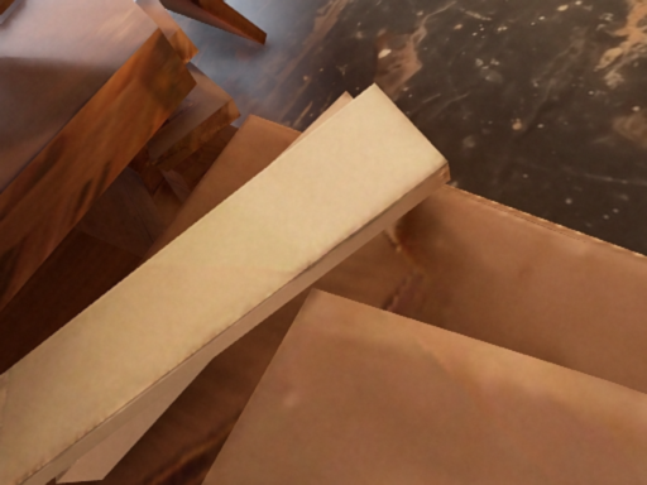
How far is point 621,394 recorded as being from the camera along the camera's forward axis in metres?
0.121

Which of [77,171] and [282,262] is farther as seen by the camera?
[77,171]

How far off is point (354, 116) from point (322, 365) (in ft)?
0.386

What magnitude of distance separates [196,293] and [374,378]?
0.319 feet

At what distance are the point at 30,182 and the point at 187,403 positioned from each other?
0.185 metres

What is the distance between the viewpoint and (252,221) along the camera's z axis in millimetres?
206

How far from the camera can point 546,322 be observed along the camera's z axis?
0.589ft

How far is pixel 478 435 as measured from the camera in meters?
0.134

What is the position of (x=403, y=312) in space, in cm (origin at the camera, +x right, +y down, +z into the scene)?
(4.0, 3.5, 20.8)

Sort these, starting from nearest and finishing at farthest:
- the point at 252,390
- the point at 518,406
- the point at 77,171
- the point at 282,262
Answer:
the point at 518,406
the point at 282,262
the point at 252,390
the point at 77,171

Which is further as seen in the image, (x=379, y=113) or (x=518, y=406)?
(x=379, y=113)

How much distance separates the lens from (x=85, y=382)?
0.692ft

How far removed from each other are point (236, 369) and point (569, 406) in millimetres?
169

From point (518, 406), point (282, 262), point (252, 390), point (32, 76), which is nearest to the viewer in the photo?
point (518, 406)

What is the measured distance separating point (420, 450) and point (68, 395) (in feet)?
0.578

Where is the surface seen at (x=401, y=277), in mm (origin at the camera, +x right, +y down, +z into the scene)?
(40, 18, 216)

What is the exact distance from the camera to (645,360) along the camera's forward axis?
160 millimetres

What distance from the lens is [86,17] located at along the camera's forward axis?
0.333 m

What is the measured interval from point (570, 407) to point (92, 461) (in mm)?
244

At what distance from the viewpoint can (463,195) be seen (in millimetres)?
216

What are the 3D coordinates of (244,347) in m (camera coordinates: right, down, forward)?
(-0.045, 0.061, 0.242)

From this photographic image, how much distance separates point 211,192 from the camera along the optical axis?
303mm

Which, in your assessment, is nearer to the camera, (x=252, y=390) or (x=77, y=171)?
(x=252, y=390)
